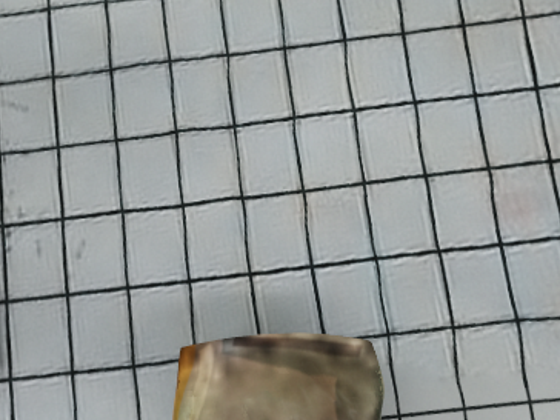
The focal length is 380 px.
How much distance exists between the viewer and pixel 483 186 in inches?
8.97

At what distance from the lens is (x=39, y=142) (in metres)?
0.26

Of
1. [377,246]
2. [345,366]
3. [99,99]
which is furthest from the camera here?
[99,99]

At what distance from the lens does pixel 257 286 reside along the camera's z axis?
0.749 feet

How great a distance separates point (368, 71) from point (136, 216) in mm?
173

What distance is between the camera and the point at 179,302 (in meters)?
0.23

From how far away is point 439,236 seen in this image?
22.5 centimetres

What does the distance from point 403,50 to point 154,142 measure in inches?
6.66

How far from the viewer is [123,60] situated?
0.26 meters

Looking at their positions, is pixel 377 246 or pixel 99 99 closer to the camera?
pixel 377 246

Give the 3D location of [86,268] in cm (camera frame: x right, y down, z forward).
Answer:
(-11.8, 3.8, 23.9)

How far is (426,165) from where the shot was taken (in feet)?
0.77

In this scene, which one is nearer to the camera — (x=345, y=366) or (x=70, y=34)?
(x=345, y=366)

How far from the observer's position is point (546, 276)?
0.705 feet

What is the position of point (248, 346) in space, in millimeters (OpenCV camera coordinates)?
(-13, 60, 159)

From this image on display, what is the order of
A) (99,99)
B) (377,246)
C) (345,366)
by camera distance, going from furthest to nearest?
1. (99,99)
2. (377,246)
3. (345,366)

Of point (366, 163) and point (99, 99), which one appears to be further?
point (99, 99)

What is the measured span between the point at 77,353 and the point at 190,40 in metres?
0.21

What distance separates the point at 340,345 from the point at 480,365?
113 mm

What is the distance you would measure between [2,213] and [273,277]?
6.96 inches

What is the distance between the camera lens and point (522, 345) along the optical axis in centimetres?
20.9

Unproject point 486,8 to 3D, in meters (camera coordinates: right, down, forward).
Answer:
(0.134, -0.127, 0.249)

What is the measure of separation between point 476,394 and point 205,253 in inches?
7.15
